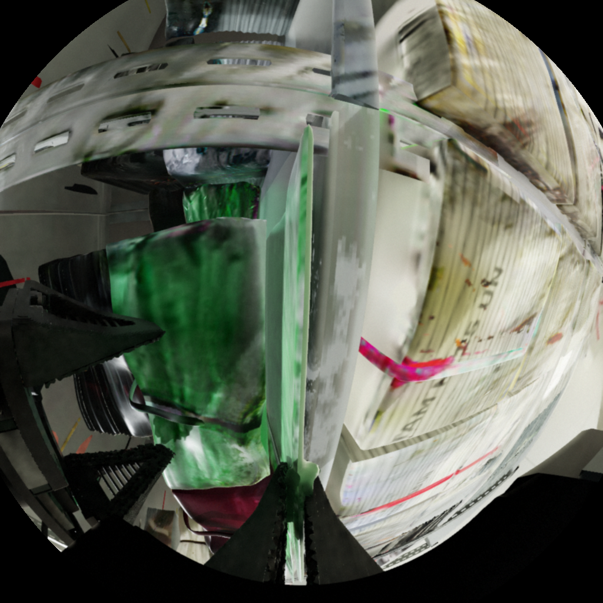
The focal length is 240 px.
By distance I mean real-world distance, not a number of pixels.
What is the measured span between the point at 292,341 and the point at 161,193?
46.2cm

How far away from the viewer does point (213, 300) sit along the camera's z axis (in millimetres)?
120

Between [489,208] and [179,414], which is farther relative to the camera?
[179,414]

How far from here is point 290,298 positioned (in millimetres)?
72

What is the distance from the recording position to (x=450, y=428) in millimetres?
195

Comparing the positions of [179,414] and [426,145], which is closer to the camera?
[426,145]

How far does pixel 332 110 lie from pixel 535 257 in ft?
0.641

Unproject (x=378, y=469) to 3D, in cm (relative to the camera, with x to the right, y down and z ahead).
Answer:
(7.2, 15.7, 17.8)

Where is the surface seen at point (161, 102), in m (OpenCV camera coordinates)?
(-0.062, -0.087, 0.066)

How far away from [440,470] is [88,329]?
39.1 centimetres

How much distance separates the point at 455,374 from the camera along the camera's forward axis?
5.75 inches

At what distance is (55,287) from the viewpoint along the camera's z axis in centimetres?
11.7

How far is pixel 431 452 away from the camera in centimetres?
19.6

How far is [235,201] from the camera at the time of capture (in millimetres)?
348

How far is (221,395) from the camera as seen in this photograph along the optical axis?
0.427ft

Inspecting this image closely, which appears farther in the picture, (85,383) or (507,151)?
(85,383)

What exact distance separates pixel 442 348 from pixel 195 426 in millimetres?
168
